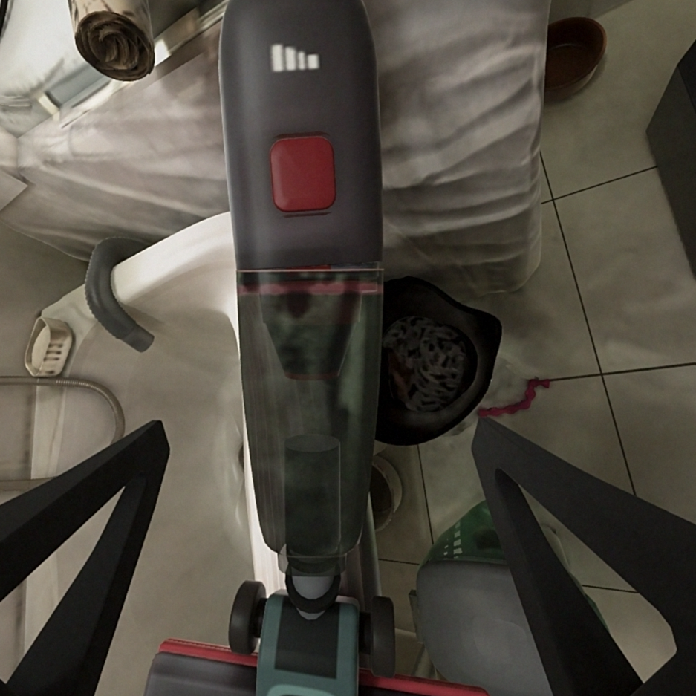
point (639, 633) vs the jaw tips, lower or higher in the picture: lower
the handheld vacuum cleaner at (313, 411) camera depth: 18.4 cm
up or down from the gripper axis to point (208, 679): down
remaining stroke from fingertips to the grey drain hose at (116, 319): 30.3 cm
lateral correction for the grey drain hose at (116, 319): left
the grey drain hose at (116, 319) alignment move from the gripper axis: left: 25.0 cm, then down: 11.3 cm
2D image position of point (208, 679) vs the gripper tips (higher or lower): lower
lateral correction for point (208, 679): left
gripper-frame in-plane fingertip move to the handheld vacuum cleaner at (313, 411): left: 0.3 cm, then down: 4.4 cm
